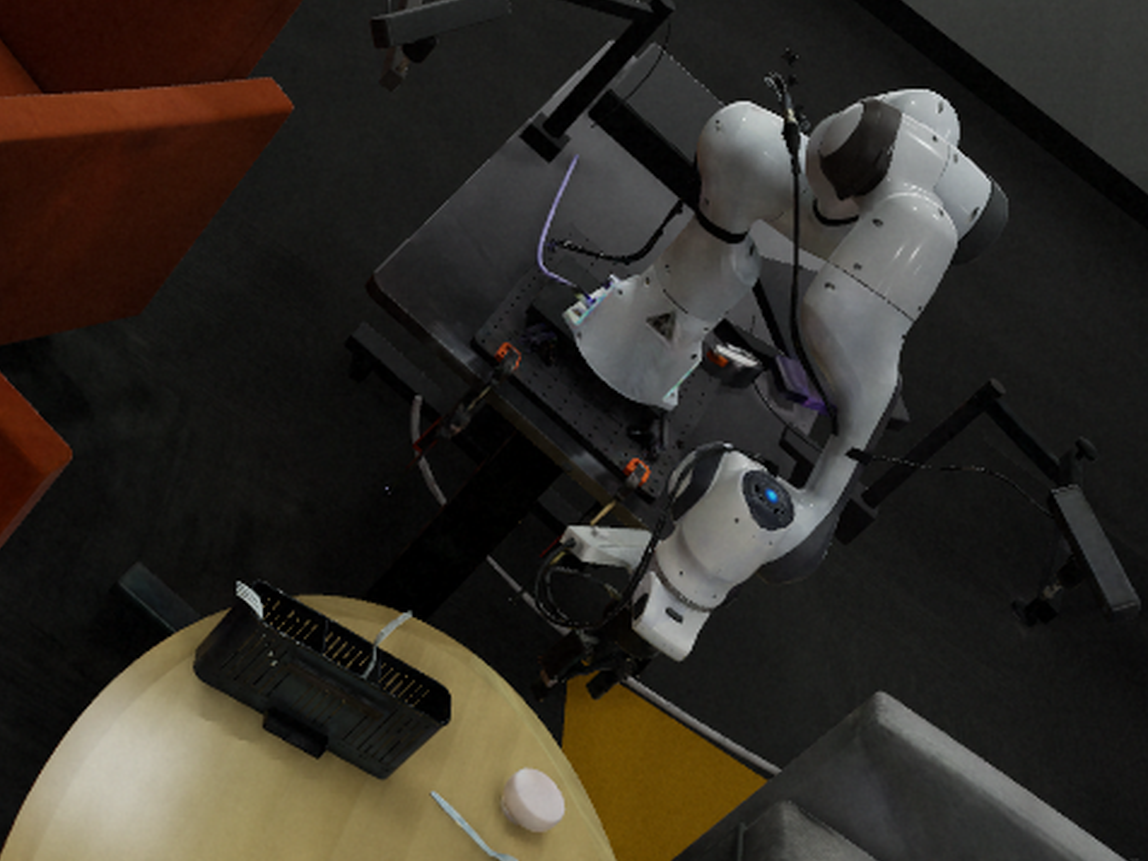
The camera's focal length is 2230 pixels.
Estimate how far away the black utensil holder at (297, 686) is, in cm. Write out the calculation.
Real span ≈ 26.1 cm
Edges: (217, 627), (421, 746)
Span in the image = √((421 - 217)² + (746 - 627)²) = 236 px
Depth = focal length × real span / span in the image = 2230 × 26.1 / 236 = 246.6 cm
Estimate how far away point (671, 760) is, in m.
3.85
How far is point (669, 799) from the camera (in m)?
3.77
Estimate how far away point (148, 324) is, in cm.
375.4
